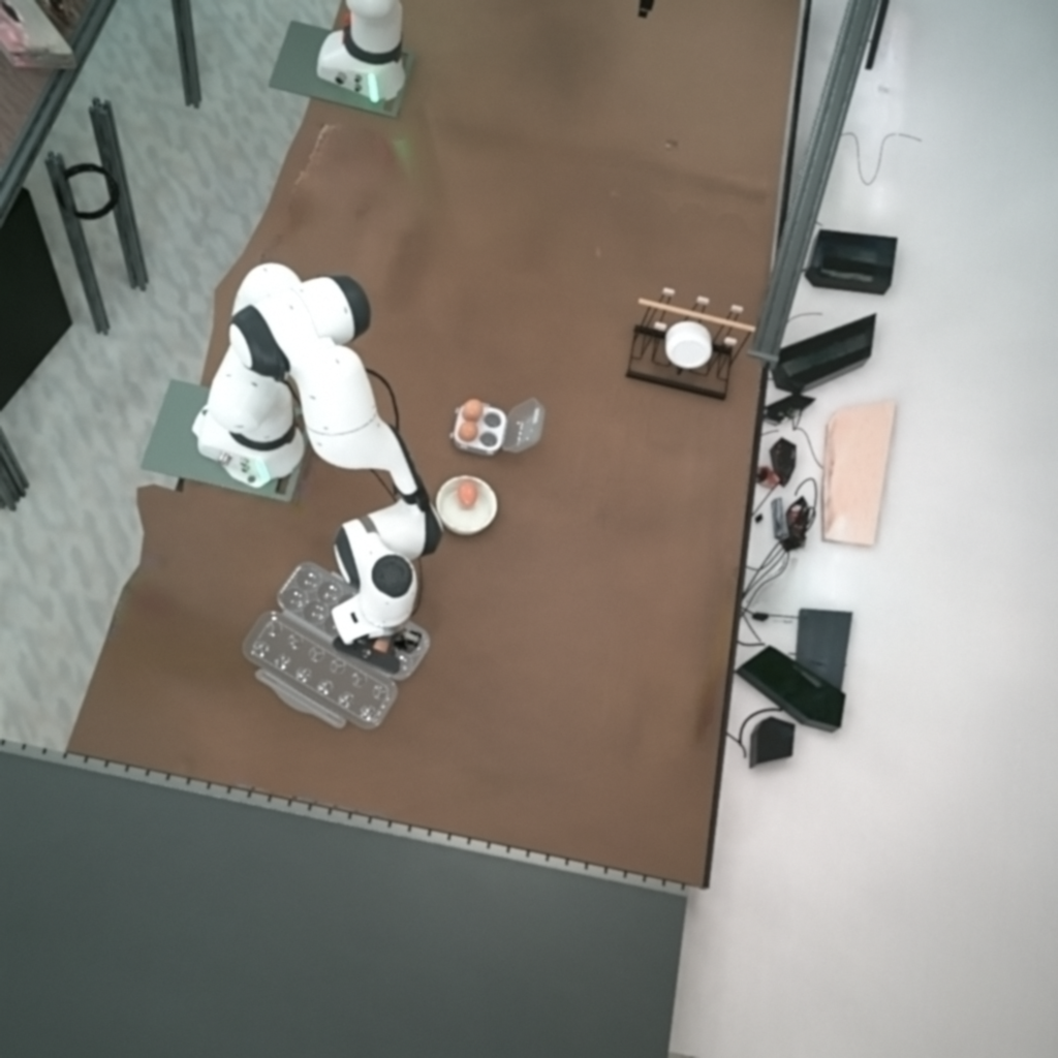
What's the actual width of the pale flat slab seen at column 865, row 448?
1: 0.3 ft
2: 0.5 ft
2

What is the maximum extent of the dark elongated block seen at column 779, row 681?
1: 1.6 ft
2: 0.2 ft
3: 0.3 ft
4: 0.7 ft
4

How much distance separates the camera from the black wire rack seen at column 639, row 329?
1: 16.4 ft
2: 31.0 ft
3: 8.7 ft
3

